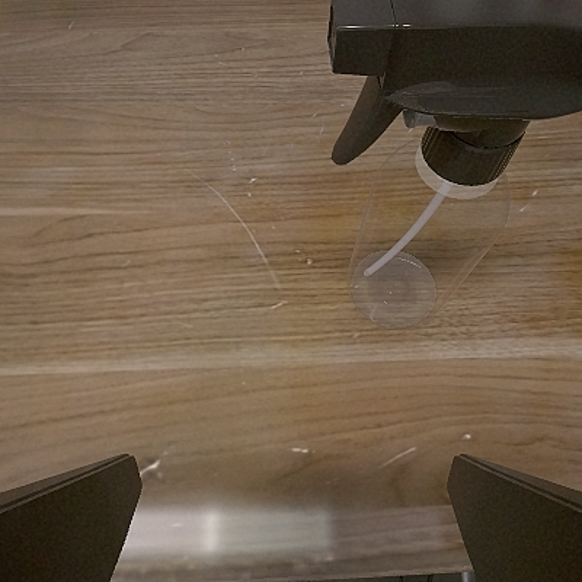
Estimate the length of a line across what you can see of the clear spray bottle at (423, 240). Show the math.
Physical span ≈ 5.3 cm
Edges: (363, 214), (476, 263)
Apparent span = √((476 − 363)² + (263 − 214)²) = 123 px
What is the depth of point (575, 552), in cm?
6.2
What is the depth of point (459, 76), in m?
0.133
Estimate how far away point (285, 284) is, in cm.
29.0
